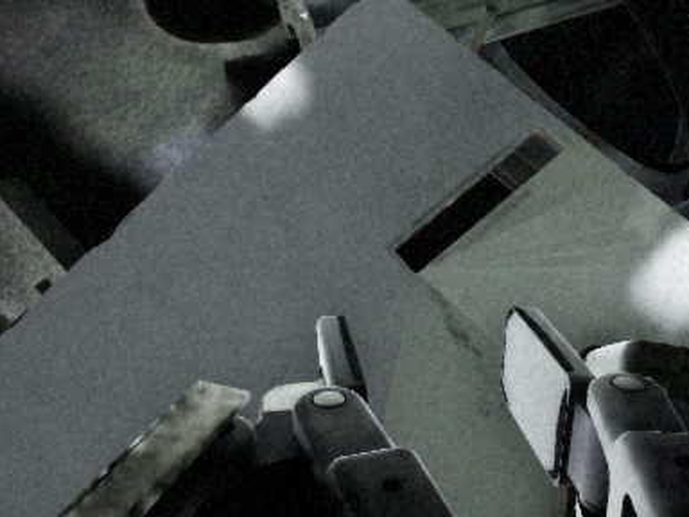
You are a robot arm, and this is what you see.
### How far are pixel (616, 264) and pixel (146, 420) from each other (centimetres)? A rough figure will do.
14

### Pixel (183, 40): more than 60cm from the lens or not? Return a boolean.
false

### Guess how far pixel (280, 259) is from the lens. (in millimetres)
217

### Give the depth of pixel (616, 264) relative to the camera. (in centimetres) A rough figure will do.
22

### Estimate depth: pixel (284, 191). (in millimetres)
222

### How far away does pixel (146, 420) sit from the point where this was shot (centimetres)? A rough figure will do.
20

